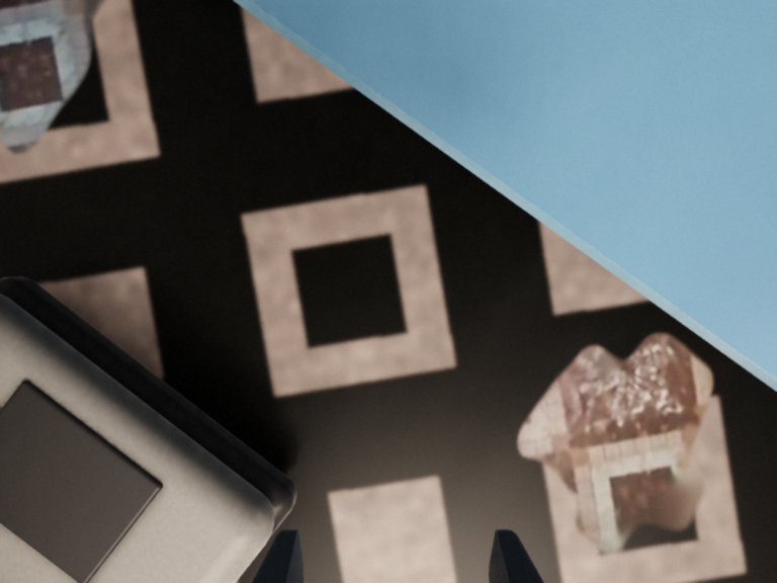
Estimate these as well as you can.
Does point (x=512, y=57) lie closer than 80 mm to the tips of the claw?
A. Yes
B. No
B.
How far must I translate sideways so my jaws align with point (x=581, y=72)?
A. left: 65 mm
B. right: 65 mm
B.
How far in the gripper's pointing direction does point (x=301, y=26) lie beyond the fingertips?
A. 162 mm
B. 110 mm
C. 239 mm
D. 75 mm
A.
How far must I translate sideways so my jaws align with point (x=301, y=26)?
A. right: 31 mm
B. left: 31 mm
B.
